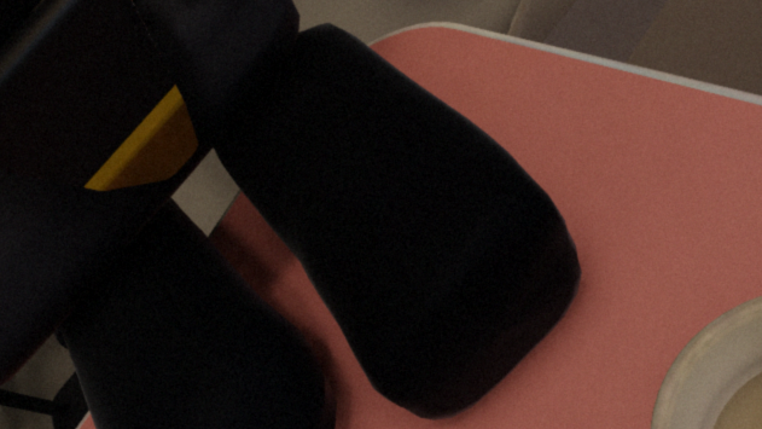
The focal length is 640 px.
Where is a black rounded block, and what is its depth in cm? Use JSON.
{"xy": [472, 251], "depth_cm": 13.8}
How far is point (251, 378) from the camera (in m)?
0.17
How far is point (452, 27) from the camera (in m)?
0.27
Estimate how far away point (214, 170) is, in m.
0.85
